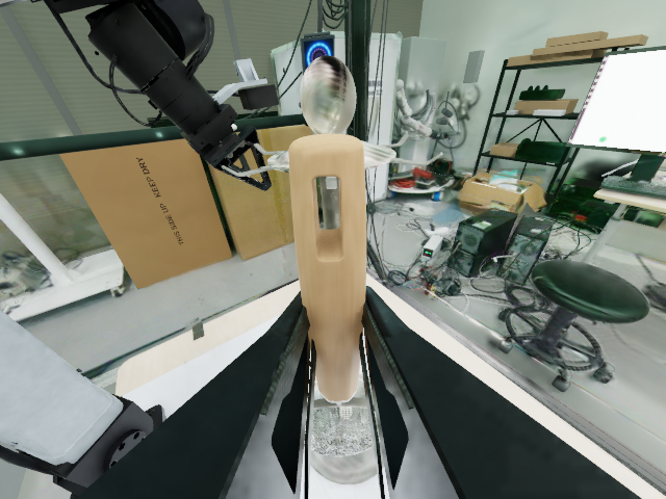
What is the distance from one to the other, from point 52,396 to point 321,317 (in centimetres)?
27.5

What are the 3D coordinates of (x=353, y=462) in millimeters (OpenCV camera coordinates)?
(27, 284, 315)

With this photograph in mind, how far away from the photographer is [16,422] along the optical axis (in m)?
0.177

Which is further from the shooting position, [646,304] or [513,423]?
[646,304]

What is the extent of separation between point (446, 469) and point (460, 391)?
1.4 cm

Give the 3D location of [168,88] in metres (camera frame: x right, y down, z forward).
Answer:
(-0.177, -0.172, 0.253)

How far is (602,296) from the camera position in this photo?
80.1cm

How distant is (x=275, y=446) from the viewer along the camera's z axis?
0.231 ft

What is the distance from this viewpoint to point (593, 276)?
0.886 meters

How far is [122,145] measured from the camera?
0.678 meters

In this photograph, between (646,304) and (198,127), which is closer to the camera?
(198,127)

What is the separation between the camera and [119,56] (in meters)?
0.229

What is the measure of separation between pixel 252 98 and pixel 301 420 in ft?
1.123

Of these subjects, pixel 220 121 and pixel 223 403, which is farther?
pixel 220 121

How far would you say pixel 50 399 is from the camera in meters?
0.194

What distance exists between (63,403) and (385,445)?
28.9 centimetres

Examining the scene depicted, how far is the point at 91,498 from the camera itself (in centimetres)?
2.9
